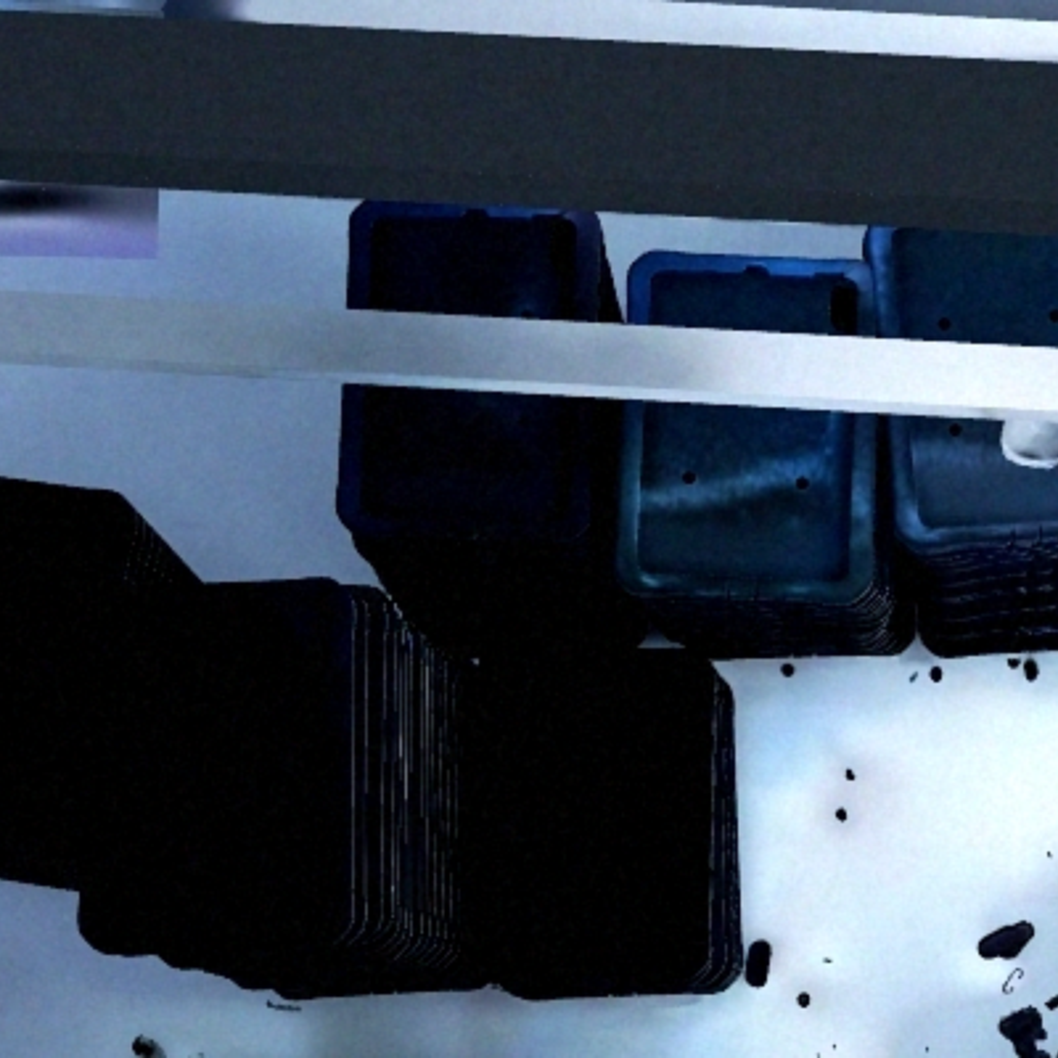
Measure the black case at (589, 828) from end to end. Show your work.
Physical span ~ 20.3 cm
Endpoints: (586, 978), (593, 648)
Span in pixels = sqrt((593 - 586)**2 + (978 - 648)**2) = 330 px
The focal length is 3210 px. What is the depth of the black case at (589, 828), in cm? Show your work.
Depth = focal length * physical span / span in pixels = 3210 * 20.3 / 330 = 197.5 cm
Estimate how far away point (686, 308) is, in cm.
186.3
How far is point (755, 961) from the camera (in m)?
2.04
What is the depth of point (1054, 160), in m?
1.26
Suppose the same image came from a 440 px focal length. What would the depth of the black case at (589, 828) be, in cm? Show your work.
Depth = focal length * physical span / span in pixels = 440 * 20.3 / 330 = 27.1 cm
